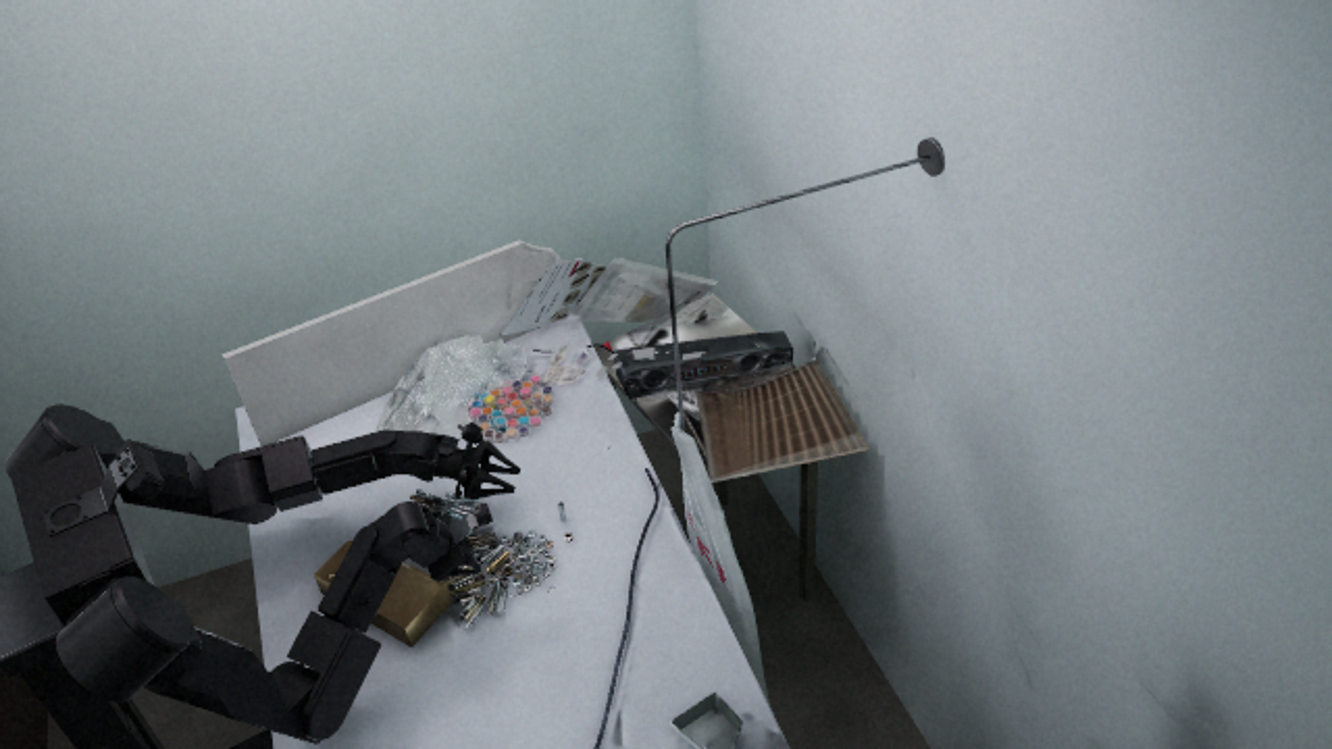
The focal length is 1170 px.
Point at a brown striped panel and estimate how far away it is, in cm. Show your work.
Position in the image: (781, 433)
Endpoints: (701, 433), (842, 404)
Size in pixels = √((842 − 701)² + (433 − 404)²) = 144 px
Physical size ≈ 30.2 cm
Depth = focal length × physical size / size in pixels = 1170 × 30.2 / 144 = 245.4 cm
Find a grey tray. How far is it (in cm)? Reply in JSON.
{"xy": [714, 712], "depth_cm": 183.8}
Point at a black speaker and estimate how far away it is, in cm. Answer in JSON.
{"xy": [739, 356], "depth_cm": 245.2}
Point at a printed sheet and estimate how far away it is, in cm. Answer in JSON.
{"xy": [567, 283], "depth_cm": 255.8}
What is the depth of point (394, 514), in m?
1.845
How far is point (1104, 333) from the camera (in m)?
1.531
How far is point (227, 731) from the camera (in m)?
2.742
